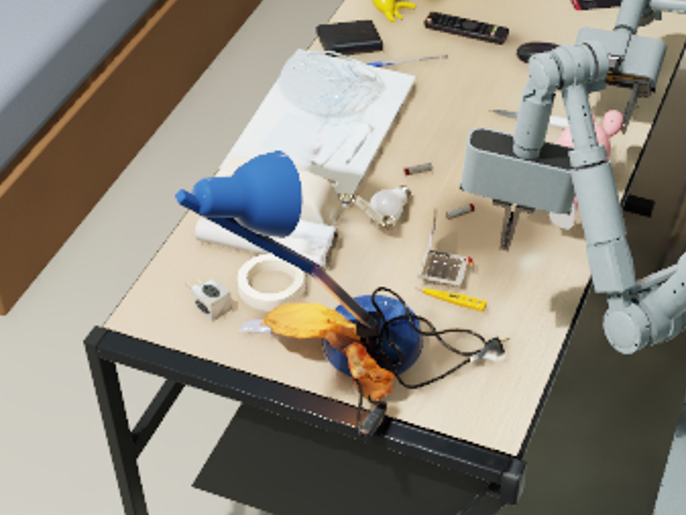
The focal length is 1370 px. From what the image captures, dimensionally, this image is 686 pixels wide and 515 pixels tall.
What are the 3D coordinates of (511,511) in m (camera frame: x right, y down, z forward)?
(0.346, 0.523, 2.773)

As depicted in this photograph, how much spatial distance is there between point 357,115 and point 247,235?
0.782 meters

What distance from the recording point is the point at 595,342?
3096 mm

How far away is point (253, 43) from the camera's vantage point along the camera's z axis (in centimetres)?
393.0

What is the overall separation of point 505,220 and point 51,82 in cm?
156.4

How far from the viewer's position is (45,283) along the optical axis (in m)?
3.271

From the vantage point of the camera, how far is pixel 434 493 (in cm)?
204.8

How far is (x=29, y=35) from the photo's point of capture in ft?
10.216

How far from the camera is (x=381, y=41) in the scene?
2613 mm

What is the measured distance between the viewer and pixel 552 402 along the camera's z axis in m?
2.976

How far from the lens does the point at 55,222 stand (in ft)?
10.804

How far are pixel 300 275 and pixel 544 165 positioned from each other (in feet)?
1.734

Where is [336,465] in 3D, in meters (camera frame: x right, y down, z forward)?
(-0.009, 0.319, 2.101)

